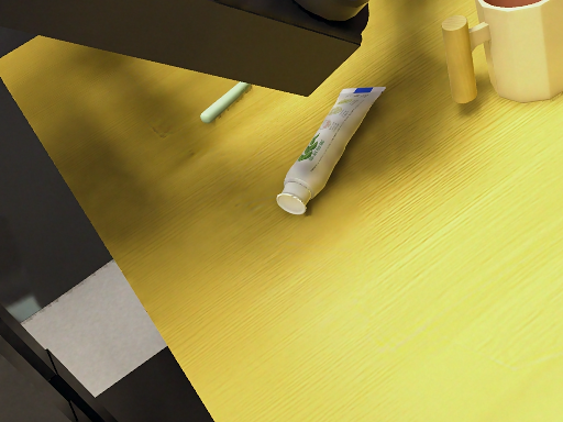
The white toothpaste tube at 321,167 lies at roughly 69.0 cm from the camera.
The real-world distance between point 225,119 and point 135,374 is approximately 63.2 cm.
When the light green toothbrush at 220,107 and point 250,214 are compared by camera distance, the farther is the light green toothbrush at 220,107.
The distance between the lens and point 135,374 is 129.8 cm.
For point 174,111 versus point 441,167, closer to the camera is point 441,167.
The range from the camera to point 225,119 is 84.1 cm.
